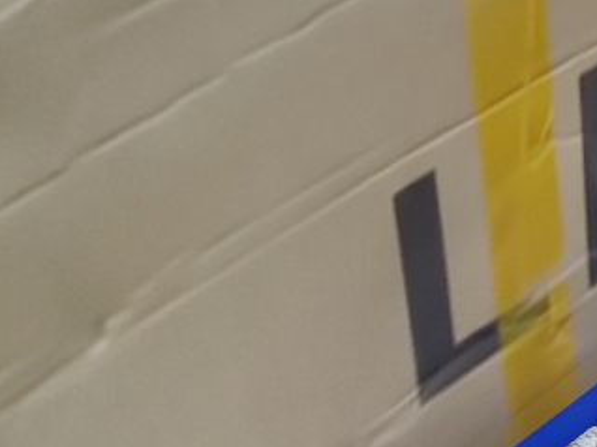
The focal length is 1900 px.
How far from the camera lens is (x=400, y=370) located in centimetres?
86.2

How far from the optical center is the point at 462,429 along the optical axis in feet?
2.996

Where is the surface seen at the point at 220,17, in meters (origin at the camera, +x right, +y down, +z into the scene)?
(-0.029, -0.076, 0.701)

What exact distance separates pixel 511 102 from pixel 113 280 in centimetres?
21.6

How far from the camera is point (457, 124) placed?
0.818m

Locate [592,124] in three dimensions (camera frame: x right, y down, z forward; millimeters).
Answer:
(135, -45, 880)

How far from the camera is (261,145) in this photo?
74.3 cm

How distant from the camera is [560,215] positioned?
894 millimetres

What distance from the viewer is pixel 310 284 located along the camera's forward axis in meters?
0.796

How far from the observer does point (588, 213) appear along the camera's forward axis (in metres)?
0.907

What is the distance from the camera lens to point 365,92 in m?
0.772

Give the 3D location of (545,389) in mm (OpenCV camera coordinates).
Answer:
(122, 82, 945)

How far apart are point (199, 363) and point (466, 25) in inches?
7.07

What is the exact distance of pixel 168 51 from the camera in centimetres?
68.9
